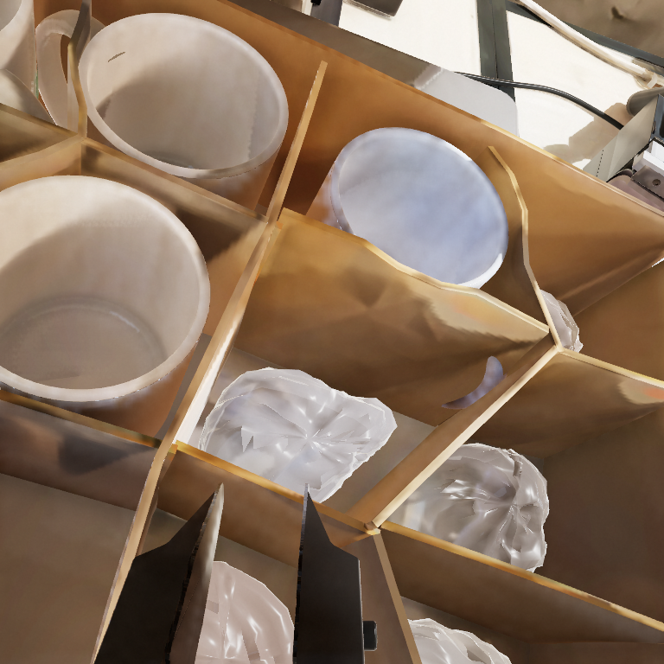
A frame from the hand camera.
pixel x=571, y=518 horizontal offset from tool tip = 13.5 cm right
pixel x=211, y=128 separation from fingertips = 22.9 cm
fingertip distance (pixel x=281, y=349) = 16.5 cm
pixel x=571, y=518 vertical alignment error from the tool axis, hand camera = 11.6 cm down
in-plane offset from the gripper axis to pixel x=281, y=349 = 0.8 cm left; 3.7 cm down
